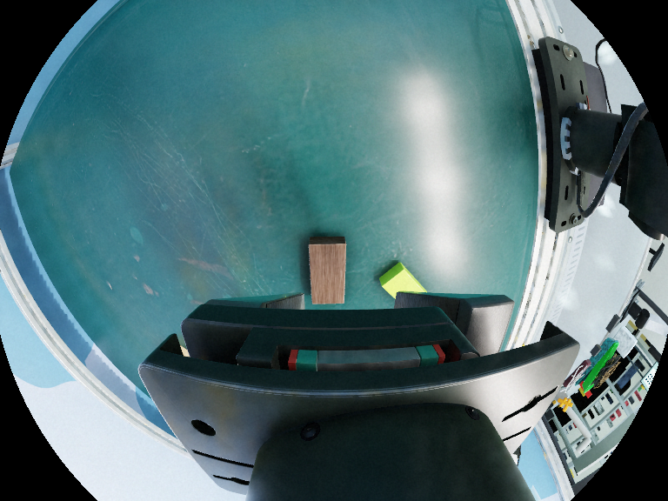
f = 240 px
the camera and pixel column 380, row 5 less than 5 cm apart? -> no
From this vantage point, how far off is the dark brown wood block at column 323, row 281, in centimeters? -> 19.1 cm, roughly.
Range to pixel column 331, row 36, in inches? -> Roughly 4.6 in.
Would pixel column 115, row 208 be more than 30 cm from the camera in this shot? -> no
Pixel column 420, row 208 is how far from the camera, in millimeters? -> About 181 mm from the camera.
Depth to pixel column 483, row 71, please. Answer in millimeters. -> About 125 mm.
